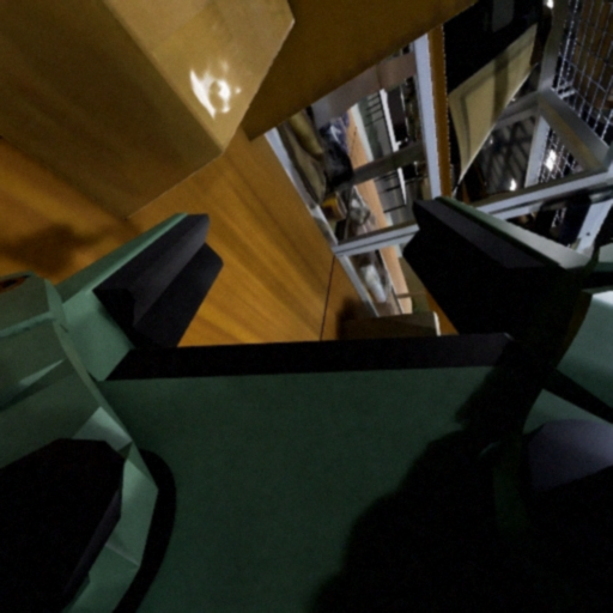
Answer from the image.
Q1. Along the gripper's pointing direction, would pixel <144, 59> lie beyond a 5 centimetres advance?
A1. Yes.

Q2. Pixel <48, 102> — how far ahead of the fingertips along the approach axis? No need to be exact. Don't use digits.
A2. Twelve centimetres.

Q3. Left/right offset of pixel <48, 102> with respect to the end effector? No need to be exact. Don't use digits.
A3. Left: eighteen centimetres.

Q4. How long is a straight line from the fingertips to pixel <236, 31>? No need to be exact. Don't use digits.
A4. Twenty-four centimetres.

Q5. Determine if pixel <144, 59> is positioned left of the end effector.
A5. Yes.

